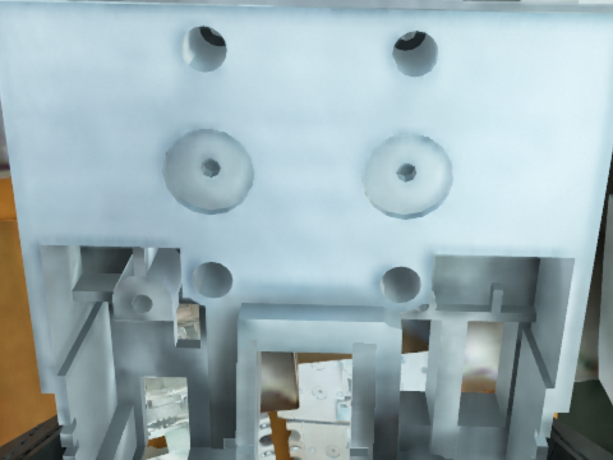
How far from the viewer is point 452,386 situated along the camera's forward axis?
0.445 ft

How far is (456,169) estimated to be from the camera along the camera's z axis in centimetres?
10.6

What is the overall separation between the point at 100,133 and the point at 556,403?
0.237ft

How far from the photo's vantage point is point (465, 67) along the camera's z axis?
0.10m

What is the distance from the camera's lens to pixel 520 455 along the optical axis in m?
0.13

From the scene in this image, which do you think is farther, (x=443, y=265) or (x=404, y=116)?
(x=443, y=265)

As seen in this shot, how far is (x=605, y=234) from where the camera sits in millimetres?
186

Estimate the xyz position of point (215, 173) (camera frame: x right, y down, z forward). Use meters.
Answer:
(-0.012, -0.007, 0.110)

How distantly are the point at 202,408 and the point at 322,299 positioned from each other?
48 mm

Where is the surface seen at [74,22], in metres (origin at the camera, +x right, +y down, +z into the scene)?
(-0.027, -0.024, 0.100)

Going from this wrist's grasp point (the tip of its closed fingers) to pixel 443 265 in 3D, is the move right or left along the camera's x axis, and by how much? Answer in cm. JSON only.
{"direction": "right", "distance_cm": 2.1}

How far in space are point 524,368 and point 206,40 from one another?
0.07m

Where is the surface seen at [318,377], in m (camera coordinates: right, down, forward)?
(0.009, 0.107, 0.617)

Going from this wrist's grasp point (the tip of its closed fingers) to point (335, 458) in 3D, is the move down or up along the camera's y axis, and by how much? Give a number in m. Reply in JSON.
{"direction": "down", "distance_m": 0.144}

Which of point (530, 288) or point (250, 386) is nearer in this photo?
point (250, 386)

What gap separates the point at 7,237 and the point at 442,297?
454mm

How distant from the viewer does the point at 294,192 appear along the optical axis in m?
0.11

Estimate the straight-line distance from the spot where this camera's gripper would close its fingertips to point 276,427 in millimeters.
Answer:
546

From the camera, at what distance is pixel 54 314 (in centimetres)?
11.9

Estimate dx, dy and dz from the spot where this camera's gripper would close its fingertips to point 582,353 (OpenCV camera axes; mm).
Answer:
(65, 1, 55)

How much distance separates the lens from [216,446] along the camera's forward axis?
0.12 meters

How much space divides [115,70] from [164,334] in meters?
0.06

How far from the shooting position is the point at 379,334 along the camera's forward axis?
0.362ft

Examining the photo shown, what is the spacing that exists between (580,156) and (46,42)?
0.07m
